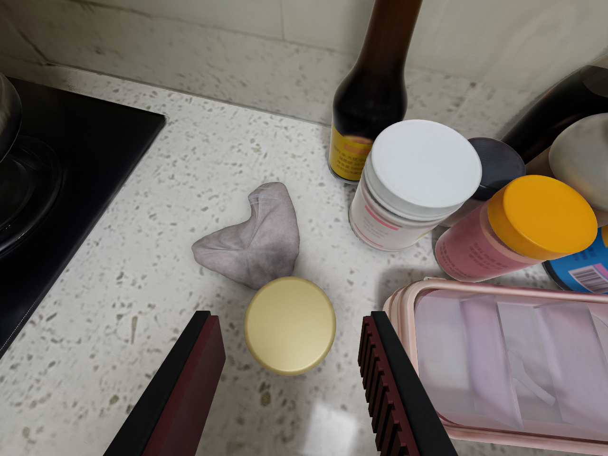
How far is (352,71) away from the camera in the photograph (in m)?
0.224

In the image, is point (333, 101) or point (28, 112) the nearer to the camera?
point (333, 101)

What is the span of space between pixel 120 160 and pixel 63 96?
0.587 ft

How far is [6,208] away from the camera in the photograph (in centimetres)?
30.1

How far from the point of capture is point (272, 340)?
0.282 feet

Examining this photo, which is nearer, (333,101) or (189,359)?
(189,359)

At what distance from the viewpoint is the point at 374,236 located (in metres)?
0.268

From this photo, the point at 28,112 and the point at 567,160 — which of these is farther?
the point at 28,112

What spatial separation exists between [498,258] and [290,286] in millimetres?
207

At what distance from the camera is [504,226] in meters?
0.191

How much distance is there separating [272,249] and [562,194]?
0.254m

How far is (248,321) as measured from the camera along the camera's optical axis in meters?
0.088

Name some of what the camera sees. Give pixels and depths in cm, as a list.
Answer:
- grey cloth (265, 259): 27.0 cm
- black pan support (41, 167): 32.1 cm

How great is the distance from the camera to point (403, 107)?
0.763ft

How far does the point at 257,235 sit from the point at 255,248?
15 millimetres

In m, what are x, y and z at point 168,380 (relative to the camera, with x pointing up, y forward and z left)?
(-0.037, 0.061, 0.033)

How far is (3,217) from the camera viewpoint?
0.988 feet

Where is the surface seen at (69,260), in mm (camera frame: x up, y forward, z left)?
(-37, 291, 273)
